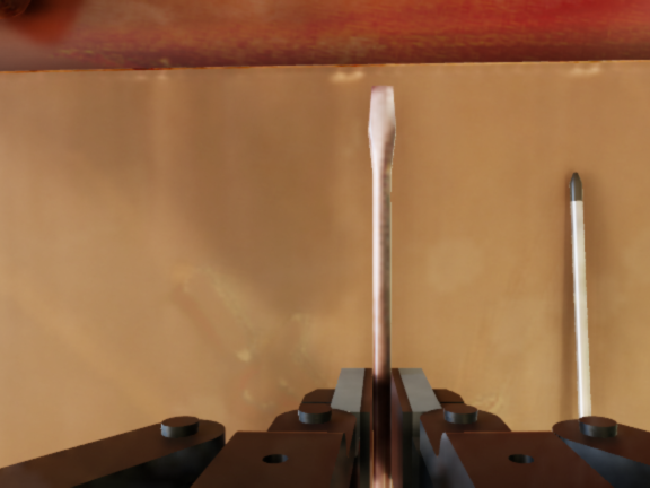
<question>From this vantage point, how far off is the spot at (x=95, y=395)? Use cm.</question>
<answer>17.2 centimeters.</answer>
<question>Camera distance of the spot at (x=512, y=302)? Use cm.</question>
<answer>16.4 centimeters.</answer>
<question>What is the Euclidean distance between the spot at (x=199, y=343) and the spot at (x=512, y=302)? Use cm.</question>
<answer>8.8 centimeters.</answer>
